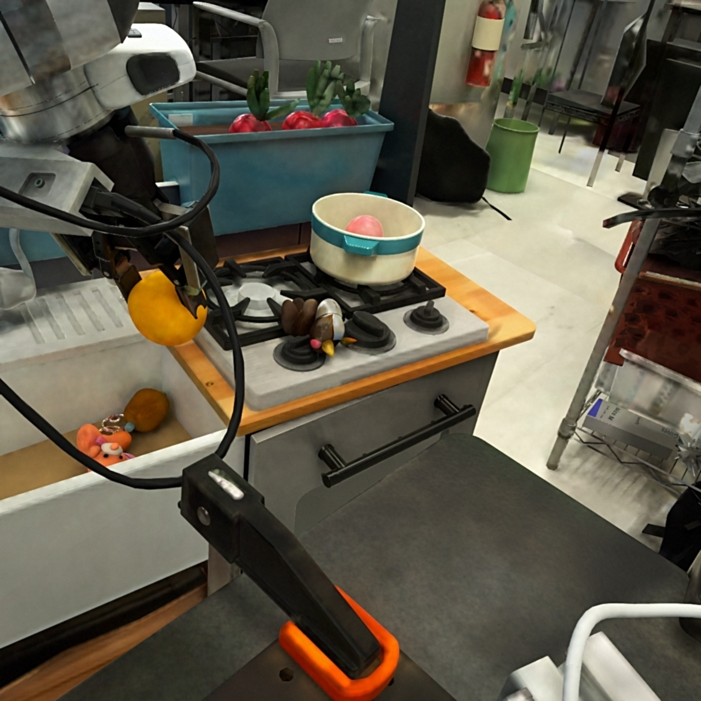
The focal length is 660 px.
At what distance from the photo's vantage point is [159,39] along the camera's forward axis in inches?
16.45

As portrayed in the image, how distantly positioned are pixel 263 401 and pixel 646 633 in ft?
1.190

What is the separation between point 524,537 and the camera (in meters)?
0.314

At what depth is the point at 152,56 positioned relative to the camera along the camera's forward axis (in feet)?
1.330

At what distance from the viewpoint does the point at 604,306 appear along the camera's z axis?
6.930 ft

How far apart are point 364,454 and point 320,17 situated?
1739mm

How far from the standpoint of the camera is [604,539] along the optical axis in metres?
0.320

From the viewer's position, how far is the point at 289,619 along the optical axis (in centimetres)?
26.1

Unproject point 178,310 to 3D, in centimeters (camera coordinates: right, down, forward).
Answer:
(-13.8, -3.2, 52.8)

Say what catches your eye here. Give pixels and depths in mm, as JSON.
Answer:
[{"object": "brown toy", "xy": [310, 315], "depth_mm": 610}, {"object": "stove knob", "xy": [363, 328], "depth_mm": 650}, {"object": "orange fruit", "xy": [162, 305], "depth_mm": 526}]

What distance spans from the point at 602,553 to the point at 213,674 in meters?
0.186

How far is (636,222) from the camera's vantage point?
1.374 metres

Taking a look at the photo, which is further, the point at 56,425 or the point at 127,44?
the point at 56,425

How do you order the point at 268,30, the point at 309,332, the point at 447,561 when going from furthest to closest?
the point at 268,30
the point at 309,332
the point at 447,561

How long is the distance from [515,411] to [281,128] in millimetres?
1023

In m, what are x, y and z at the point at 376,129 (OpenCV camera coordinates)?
(0.030, -0.257, 0.767)

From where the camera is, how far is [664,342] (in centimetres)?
129.7

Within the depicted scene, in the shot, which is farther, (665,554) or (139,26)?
(665,554)
